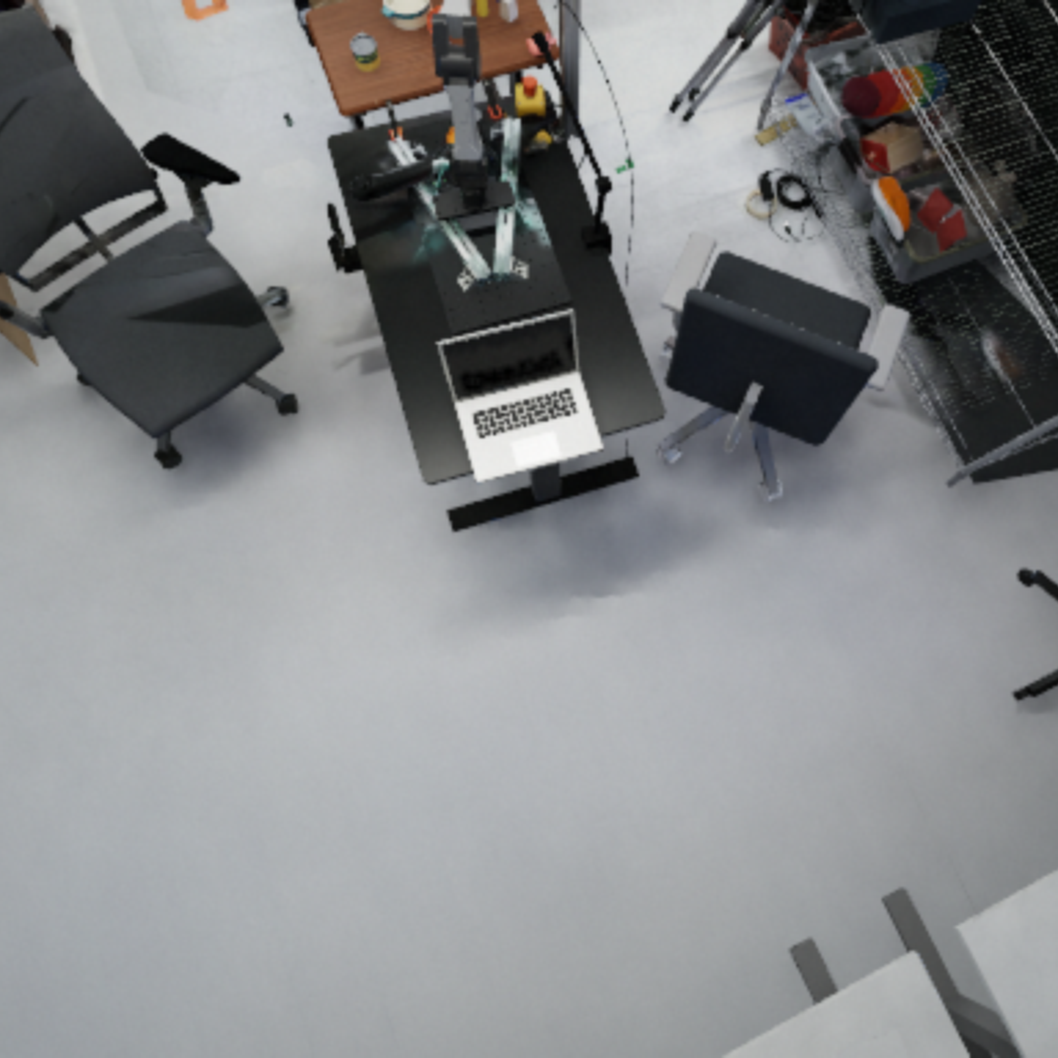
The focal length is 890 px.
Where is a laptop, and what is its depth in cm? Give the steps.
Pixel: (541, 422)
Edge pixels: (504, 325), (542, 468)
Apparent size = √((542 - 504)² + (468 - 325)²) = 148 px
Physical size ≈ 33.9 cm
Depth = focal length × physical size / apparent size = 890 × 33.9 / 148 = 203.9 cm
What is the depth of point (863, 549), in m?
2.814
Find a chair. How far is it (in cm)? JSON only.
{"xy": [6, 136], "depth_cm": 207.8}
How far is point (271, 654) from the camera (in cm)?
261.9
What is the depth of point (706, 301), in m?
1.901
